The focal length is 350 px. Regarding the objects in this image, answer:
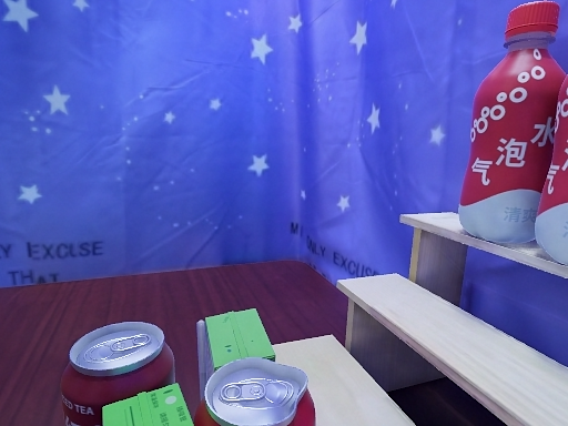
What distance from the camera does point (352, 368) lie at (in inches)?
11.68

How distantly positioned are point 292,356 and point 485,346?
153mm

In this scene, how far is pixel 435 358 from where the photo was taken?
0.221m

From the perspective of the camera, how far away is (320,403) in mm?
256

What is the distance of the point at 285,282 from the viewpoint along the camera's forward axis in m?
0.623

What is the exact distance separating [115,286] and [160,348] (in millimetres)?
413

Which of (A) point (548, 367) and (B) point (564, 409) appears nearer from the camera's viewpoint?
(B) point (564, 409)

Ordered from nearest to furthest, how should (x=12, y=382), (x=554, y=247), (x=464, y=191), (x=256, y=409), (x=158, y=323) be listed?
(x=256, y=409)
(x=554, y=247)
(x=464, y=191)
(x=12, y=382)
(x=158, y=323)

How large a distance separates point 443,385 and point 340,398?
0.169 metres

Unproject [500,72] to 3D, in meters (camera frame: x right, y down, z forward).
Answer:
(0.148, -0.096, 0.240)

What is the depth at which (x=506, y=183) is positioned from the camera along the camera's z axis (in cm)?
24.0

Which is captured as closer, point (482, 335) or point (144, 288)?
point (482, 335)

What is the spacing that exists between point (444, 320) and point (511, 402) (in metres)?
0.086

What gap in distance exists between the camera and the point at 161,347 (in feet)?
0.730

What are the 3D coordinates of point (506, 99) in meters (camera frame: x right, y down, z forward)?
(0.148, -0.075, 0.234)

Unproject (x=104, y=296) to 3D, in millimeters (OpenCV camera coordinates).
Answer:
(-276, 129, 543)

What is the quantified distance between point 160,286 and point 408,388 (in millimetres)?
407

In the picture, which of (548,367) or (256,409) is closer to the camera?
(256,409)

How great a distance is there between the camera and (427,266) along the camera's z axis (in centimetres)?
34.0

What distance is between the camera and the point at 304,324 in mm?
481

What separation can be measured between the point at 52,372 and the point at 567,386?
0.439 metres

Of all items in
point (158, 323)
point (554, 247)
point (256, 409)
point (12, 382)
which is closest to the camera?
point (256, 409)

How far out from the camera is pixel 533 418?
17.2 centimetres
